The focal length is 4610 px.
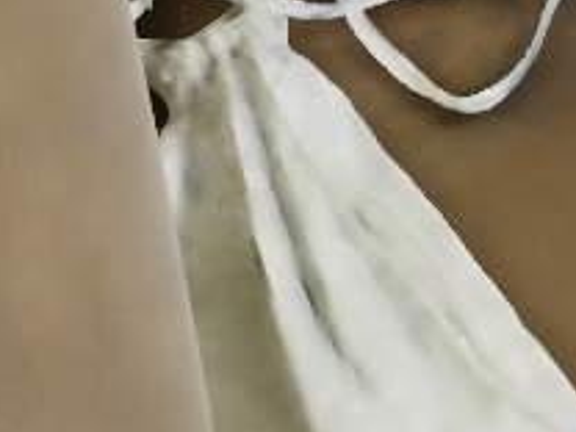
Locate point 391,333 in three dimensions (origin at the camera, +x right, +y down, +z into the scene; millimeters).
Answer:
(35, 40, 1550)

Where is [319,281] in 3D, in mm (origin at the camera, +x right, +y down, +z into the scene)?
(11, 22, 1558)

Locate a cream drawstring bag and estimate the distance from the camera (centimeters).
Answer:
[306, 311], 155.6 centimeters

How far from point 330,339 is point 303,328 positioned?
12 mm

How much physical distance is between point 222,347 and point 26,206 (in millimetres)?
301

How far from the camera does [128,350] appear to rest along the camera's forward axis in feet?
4.297

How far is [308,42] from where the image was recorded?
5.451 ft

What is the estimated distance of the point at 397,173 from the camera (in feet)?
5.251

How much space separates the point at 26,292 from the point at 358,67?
0.413m

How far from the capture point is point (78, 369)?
4.165 ft

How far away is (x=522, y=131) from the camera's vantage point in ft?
5.333

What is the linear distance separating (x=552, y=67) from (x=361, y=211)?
105 millimetres

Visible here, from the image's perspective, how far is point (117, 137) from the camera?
1.370m

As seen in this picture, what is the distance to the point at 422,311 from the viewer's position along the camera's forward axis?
155.3 centimetres

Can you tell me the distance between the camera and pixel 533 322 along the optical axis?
1587 mm
